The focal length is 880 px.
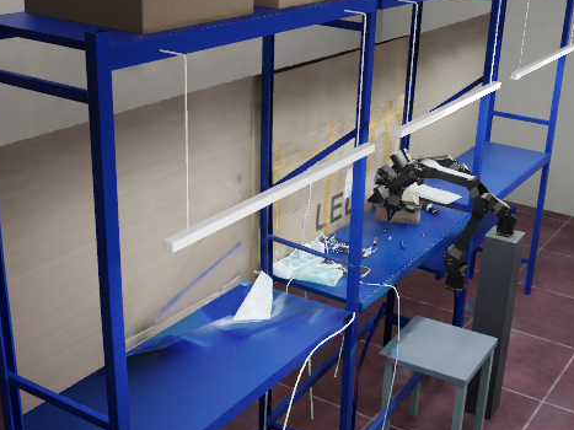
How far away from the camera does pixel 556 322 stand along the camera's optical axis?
16.099 ft

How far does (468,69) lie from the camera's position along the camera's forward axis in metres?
4.62

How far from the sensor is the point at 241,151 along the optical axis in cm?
305.0

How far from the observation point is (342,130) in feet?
11.71

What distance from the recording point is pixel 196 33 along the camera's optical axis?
6.497ft

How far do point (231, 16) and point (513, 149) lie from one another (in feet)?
10.29

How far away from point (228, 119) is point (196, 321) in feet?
2.24

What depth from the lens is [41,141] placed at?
2.27 m

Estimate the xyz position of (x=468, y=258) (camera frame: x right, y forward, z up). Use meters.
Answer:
(0.846, 4.077, -0.203)

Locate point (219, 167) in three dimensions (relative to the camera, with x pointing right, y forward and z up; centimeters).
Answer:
(-22.6, 296.1, 15.8)

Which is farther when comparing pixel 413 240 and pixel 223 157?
pixel 413 240

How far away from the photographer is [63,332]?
2.50 m

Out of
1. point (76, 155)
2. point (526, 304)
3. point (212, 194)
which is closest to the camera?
point (76, 155)

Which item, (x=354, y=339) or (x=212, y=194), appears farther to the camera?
(x=354, y=339)

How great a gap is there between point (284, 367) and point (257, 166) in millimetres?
779

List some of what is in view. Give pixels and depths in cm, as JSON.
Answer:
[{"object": "grey green stool", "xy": [449, 349], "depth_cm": 361.5}]

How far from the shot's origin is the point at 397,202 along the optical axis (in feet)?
11.89

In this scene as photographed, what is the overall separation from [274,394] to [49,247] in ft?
6.59
